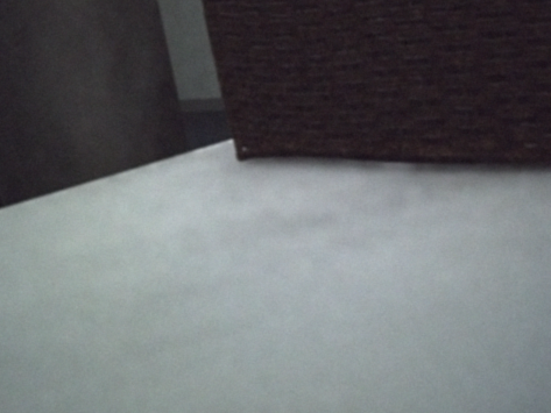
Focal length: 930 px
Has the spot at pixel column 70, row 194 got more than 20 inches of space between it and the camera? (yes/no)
yes

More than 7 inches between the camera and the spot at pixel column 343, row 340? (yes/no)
yes

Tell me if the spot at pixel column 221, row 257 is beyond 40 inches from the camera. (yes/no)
no

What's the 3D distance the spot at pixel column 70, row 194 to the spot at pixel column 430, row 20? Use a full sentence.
The spot at pixel column 70, row 194 and the spot at pixel column 430, row 20 are 11.4 inches apart.

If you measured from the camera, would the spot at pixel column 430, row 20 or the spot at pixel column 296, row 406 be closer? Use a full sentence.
In the depth comparison of the spot at pixel column 430, row 20 and the spot at pixel column 296, row 406, the closer one is the spot at pixel column 296, row 406.

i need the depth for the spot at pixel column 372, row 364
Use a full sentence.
The camera's distance to the spot at pixel column 372, row 364 comes out to 10.8 inches.

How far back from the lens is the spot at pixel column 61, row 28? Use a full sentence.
Relative to the camera, the spot at pixel column 61, row 28 sits at a depth of 28.4 inches.

